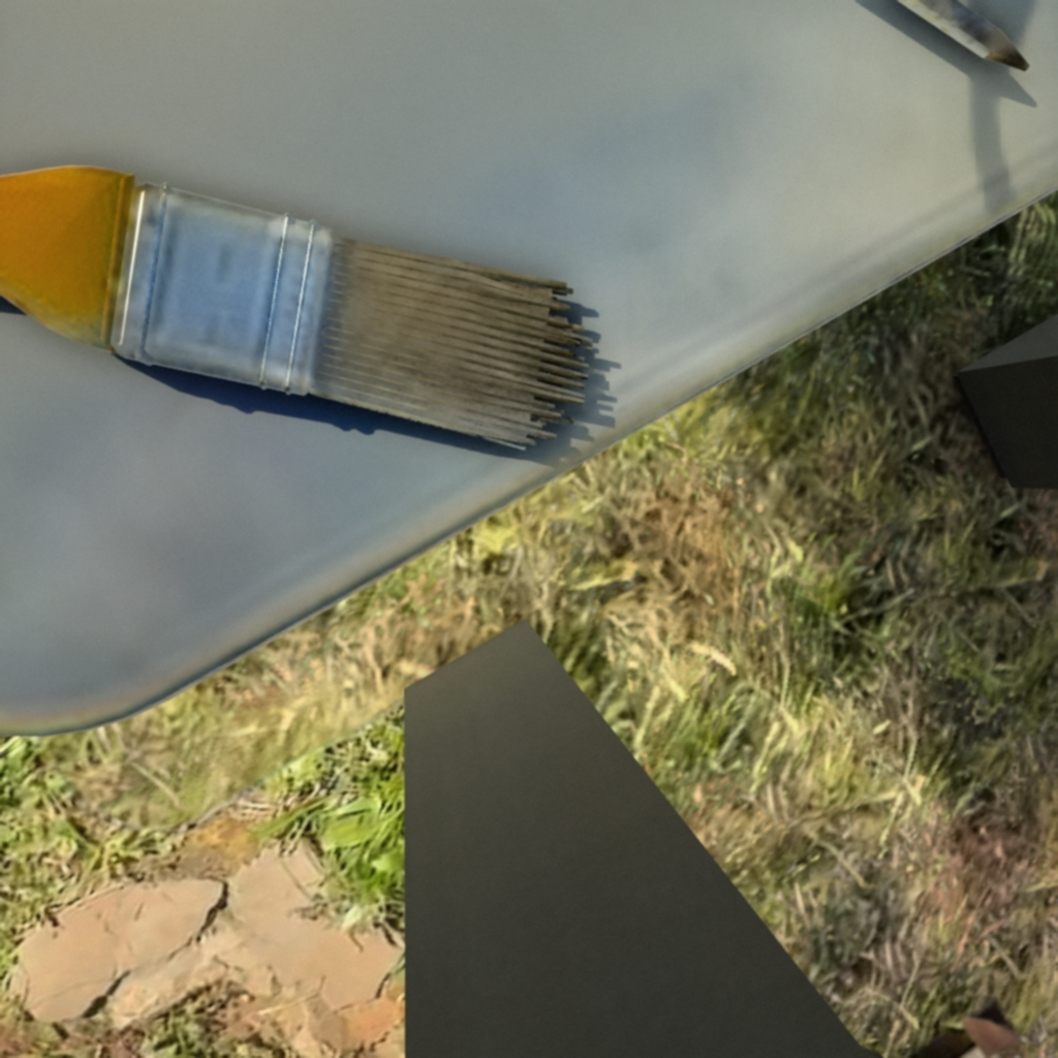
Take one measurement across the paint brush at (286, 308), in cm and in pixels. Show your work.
Real size ≈ 2.6 cm
Opposite edges: (267, 388), (309, 221)
Apparent size = √((309 - 267)² + (388 - 221)²) = 172 px
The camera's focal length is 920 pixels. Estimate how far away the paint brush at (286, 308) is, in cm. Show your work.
Distance from the camera = focal length × real size / apparent size = 920 × 2.6 / 172 = 13.9 cm
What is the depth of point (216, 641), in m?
0.155
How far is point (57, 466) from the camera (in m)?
0.148
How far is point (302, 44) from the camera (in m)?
0.149
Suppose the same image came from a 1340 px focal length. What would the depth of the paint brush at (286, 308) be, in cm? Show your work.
Distance from the camera = focal length × real size / apparent size = 1340 × 2.6 / 172 = 20.3 cm
